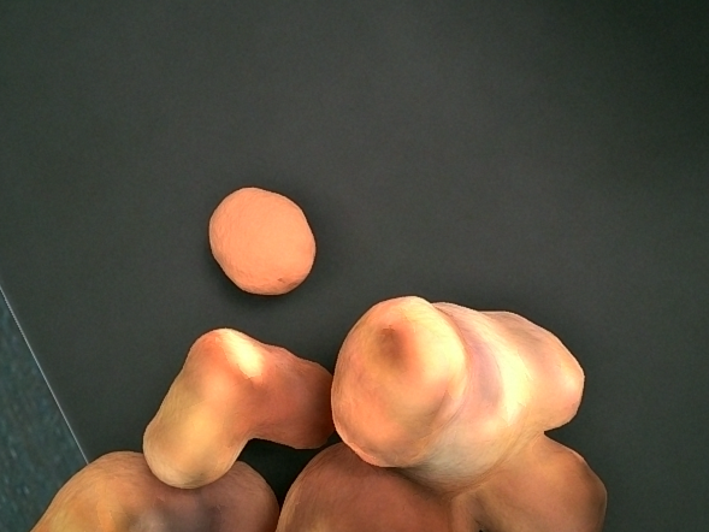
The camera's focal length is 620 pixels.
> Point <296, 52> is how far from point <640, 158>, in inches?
3.6 inches
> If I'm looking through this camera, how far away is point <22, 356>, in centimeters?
84.3 centimeters
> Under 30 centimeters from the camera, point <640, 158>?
Yes
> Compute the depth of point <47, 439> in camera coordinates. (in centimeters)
83.4 centimeters
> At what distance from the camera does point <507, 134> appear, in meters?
0.151 meters
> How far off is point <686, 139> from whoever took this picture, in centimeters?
14.1 centimeters
